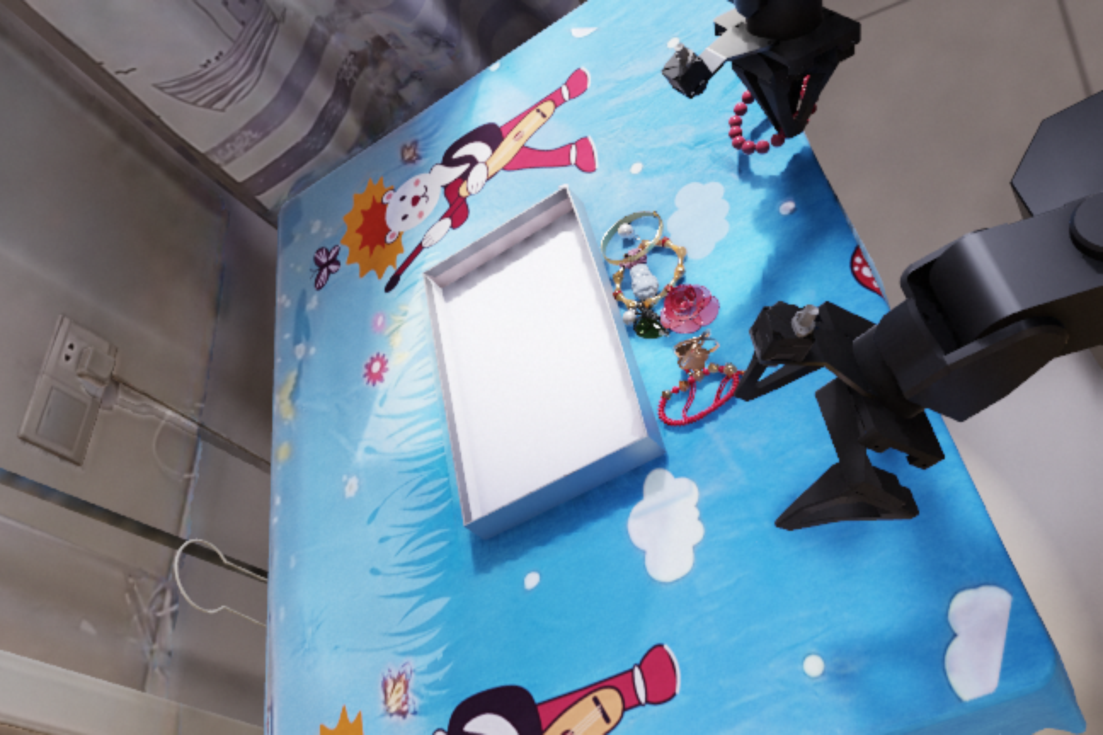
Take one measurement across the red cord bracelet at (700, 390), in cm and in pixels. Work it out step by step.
True size ≈ 7.1 cm
Edges: (659, 414), (736, 370)
Size in the image = √((736 − 659)² + (414 − 370)²) = 89 px
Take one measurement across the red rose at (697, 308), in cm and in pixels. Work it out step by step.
True size ≈ 4.7 cm
Edges: (662, 308), (720, 308)
Size in the image = 720 − 662 = 58 px
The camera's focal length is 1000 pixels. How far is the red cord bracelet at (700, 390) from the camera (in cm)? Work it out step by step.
Depth = focal length × true size / size in the image = 1000 × 7.1 / 89 = 79.8 cm
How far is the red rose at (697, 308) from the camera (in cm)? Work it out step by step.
Depth = focal length × true size / size in the image = 1000 × 4.7 / 58 = 81.0 cm
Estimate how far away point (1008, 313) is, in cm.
52.4
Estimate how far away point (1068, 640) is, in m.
1.12
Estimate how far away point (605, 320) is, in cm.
90.0
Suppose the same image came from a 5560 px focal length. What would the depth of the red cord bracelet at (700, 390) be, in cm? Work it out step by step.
Depth = focal length × true size / size in the image = 5560 × 7.1 / 89 = 443.6 cm
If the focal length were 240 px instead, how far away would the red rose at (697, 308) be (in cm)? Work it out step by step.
Depth = focal length × true size / size in the image = 240 × 4.7 / 58 = 19.4 cm
